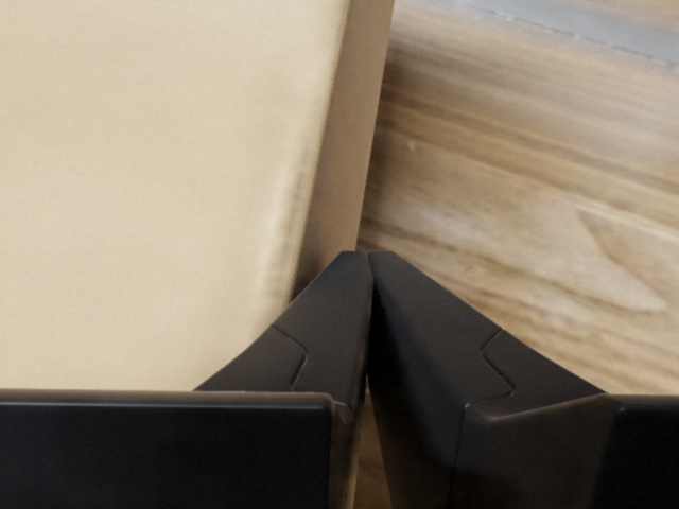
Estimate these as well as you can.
What translation, sideways and vertical only, points the jaws at the surface at column 557, row 313? Tell me briefly.
Roughly 6.3 cm to the right and 5.2 cm down.
How far to the side of the end effector does the surface at column 387, row 181 lie? Tell me briefly.
1.5 cm to the right, roughly.
Would a 5.4 cm advance of the TCP along its approach vector fall short of the surface at column 557, row 313?
Yes
In gripper-forward terms, how far away is the surface at column 569, row 175 from the tips? Tell me briefly.
Roughly 11.2 cm ahead of the tips.
Lateral offset, tool tip to the surface at column 569, row 175? Tell me briefly.
Roughly 7.5 cm to the right.
How far forward along the tool axis does the surface at column 387, row 181 sit relative to the gripper's fingertips? Answer in a sentence.
That'd be 11.7 cm.
